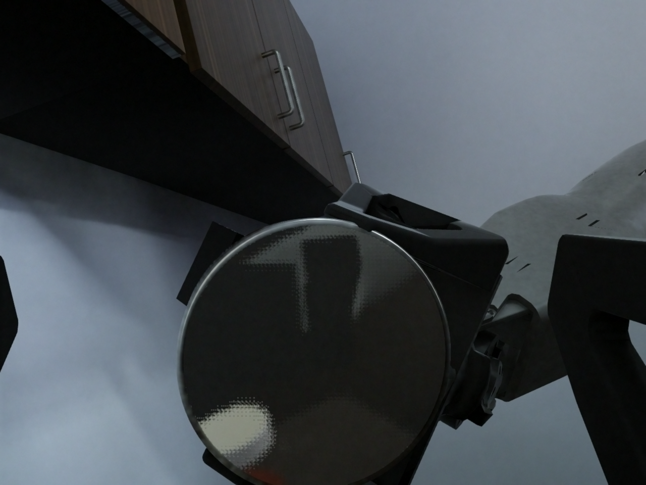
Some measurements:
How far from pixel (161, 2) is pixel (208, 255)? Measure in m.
0.512
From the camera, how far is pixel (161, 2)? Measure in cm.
69.8
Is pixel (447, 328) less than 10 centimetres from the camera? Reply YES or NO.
NO.
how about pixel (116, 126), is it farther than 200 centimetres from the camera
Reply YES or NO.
NO.
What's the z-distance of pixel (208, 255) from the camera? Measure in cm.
29.1
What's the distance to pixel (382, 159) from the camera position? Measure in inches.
80.0
